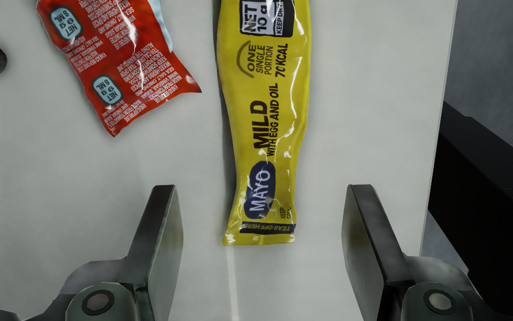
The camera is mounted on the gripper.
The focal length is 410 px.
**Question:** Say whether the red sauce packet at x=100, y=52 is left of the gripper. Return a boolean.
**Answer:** true

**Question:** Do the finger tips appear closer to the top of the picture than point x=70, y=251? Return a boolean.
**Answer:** True.

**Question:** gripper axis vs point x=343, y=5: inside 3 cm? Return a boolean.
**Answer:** false

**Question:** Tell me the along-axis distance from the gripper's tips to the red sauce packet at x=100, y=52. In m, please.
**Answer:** About 0.029 m, forward only.

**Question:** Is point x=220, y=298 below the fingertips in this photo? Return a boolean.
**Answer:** True.

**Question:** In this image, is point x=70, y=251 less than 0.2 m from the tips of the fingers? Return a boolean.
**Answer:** true

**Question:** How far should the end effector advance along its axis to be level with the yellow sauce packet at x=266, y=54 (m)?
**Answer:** The yellow sauce packet at x=266, y=54: 0.032 m.

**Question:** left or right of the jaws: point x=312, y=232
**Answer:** Right, that's it.

